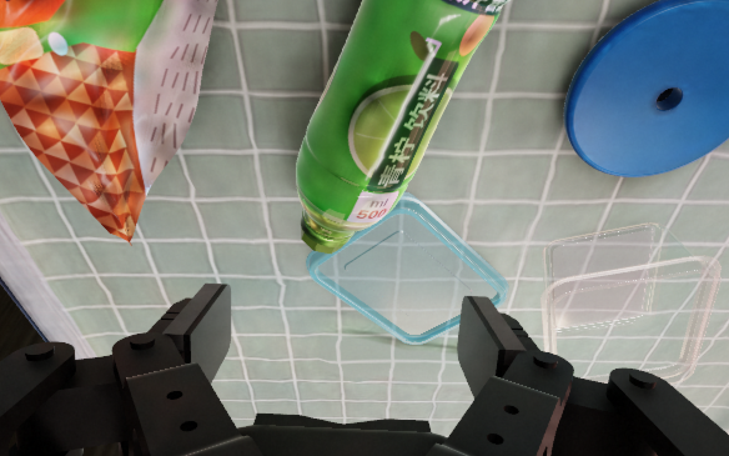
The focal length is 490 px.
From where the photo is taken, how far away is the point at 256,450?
6.4 centimetres

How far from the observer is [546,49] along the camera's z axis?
10.49 inches

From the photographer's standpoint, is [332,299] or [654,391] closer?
[654,391]

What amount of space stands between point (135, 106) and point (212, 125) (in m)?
0.058

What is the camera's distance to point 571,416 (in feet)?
0.337

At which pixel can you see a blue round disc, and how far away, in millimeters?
[623,68], 260 millimeters

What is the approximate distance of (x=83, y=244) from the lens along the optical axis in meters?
0.366

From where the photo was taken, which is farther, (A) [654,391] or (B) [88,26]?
(B) [88,26]

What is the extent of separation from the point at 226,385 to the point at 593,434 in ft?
1.500

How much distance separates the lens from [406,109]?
22.5cm

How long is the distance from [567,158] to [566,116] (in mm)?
39

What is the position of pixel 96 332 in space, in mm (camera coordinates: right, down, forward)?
(-243, 95, 439)

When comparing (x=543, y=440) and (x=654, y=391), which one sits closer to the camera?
(x=543, y=440)

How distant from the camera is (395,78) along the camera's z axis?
215 millimetres

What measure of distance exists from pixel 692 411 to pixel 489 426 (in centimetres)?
4.5

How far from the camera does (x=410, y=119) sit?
0.752ft

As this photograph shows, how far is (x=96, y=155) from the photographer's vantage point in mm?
233

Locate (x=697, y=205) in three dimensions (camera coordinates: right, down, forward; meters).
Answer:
(0.230, -0.016, 0.340)

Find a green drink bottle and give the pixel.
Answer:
(386, 81)
